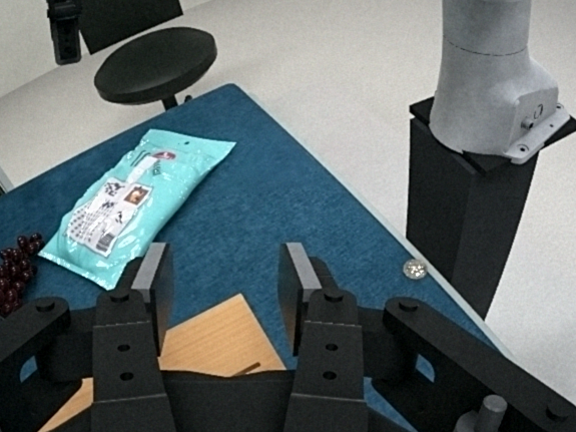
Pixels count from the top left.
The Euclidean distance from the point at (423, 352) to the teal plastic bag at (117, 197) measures 545 mm.
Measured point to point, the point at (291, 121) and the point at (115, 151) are 1326 mm apart.
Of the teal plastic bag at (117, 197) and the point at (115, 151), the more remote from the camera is the point at (115, 151).
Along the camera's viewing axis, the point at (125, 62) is 1471 mm out.
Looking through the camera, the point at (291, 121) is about 1968 mm away.
